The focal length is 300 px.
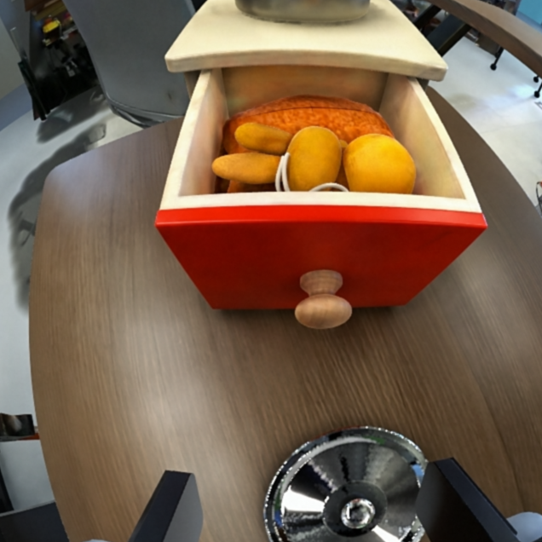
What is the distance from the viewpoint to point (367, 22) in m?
0.137

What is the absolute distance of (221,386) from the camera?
16.1 centimetres

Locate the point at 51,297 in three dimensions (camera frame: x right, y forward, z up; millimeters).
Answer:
(-166, 188, -19)

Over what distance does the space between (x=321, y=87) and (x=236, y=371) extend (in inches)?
7.04

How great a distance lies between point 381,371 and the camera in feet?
0.525

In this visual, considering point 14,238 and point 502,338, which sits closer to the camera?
point 502,338

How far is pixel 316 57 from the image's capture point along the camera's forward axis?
0.397ft

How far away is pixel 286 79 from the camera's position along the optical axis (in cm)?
16.0

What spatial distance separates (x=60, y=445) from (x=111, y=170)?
225 millimetres

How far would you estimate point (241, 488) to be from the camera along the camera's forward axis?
135 mm

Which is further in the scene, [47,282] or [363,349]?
[47,282]

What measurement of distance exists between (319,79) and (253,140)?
3.43 inches

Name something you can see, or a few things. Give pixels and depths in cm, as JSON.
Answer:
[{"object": "stuffed animal", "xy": [335, 163], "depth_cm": 11.1}, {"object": "pot lid", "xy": [353, 518], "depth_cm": 11.4}]

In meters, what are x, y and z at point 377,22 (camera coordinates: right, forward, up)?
(0.065, 0.138, 0.157)

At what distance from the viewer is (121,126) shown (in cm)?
136.7

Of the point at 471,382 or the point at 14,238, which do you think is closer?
the point at 471,382

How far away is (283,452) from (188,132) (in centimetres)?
16.1

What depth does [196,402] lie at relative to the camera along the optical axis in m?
0.157
